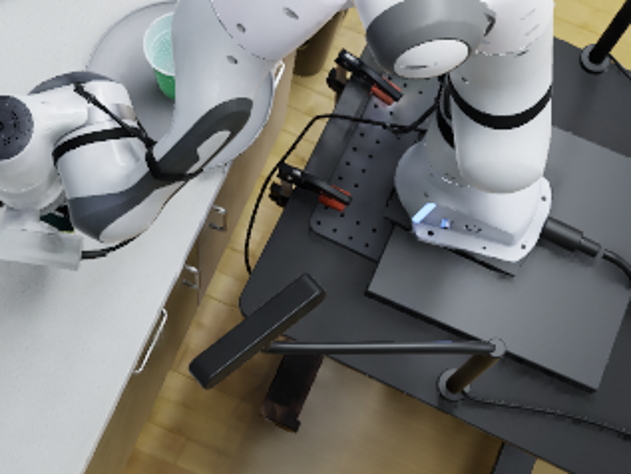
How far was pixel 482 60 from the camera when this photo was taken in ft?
4.010

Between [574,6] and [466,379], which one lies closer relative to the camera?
[466,379]

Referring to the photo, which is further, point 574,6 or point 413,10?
point 574,6

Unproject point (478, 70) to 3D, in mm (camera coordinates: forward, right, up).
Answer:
(1247, 169, 172)

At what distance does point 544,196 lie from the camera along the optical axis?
1.721 m

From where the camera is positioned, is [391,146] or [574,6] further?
[574,6]

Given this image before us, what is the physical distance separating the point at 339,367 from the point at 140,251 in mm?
921

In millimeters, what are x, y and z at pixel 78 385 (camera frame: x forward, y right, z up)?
(1547, -310, -194)

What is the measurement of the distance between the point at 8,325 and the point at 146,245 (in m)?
0.210

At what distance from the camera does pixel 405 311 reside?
168.8cm

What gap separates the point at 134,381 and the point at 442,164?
656 millimetres

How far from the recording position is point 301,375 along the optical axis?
2.349 metres

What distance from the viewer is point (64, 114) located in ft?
4.023

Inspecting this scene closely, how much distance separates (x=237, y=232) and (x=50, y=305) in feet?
3.159

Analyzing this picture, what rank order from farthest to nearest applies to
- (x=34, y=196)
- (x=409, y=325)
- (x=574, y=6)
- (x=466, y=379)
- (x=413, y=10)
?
(x=574, y=6)
(x=409, y=325)
(x=466, y=379)
(x=34, y=196)
(x=413, y=10)

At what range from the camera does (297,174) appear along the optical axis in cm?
170.0

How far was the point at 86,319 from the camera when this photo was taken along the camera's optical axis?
5.162ft

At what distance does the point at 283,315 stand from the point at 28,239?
0.306 meters

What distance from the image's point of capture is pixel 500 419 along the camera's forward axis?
1.668 m

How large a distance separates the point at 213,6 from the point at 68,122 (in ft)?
0.769

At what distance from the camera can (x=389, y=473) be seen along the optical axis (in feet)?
7.848

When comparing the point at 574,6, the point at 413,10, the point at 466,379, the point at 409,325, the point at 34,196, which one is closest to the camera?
the point at 413,10

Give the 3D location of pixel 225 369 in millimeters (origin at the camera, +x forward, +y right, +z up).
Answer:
(1295, -98, -144)
